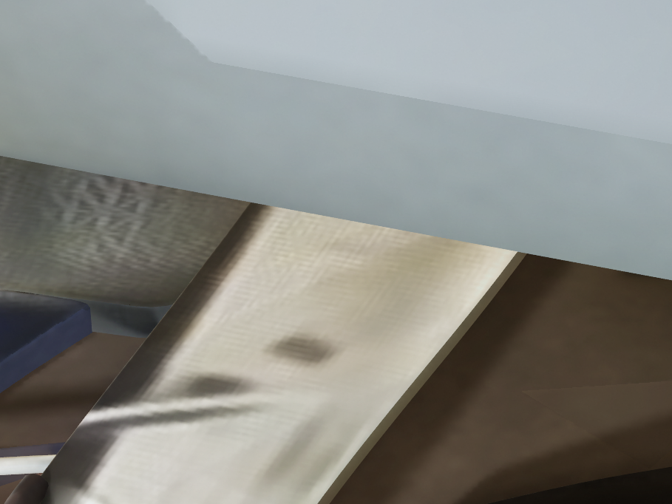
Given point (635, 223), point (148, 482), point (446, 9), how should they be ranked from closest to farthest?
point (446, 9)
point (635, 223)
point (148, 482)

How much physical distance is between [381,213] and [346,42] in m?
0.03

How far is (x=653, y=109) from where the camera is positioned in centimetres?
29.9

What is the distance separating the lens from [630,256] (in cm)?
32.2

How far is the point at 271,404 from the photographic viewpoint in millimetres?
385

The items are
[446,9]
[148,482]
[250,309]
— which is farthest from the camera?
[250,309]

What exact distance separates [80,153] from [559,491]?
0.12 m

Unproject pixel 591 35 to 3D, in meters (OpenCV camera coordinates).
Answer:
(0.034, -0.028, 0.291)

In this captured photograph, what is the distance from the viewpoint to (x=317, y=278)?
40.9 cm

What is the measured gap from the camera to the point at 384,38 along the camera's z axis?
300 mm

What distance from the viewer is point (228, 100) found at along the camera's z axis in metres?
0.32

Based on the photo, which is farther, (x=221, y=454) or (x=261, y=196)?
(x=221, y=454)

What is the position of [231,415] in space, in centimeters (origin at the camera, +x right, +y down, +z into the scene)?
(-1.8, 2.8, 38.5)

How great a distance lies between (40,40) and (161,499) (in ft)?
0.30

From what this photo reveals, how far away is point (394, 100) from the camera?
30.8 cm

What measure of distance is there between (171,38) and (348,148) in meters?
0.03

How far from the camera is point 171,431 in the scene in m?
0.39

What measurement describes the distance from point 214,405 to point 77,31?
9.7 centimetres

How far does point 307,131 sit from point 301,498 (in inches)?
2.95

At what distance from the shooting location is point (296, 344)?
1.300 ft

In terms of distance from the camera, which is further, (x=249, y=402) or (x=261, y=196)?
(x=249, y=402)

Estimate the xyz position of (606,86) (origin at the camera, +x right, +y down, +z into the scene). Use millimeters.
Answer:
(36, -22, 297)

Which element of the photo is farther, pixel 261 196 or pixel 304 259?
pixel 304 259
